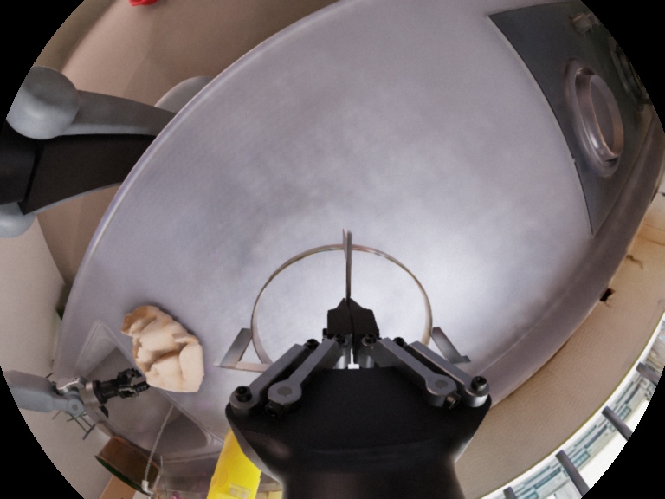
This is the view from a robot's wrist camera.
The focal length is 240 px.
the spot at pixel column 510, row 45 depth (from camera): 7.5 inches.
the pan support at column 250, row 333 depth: 9.0 inches.
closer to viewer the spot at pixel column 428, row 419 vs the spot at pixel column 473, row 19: The spot at pixel column 428, row 419.
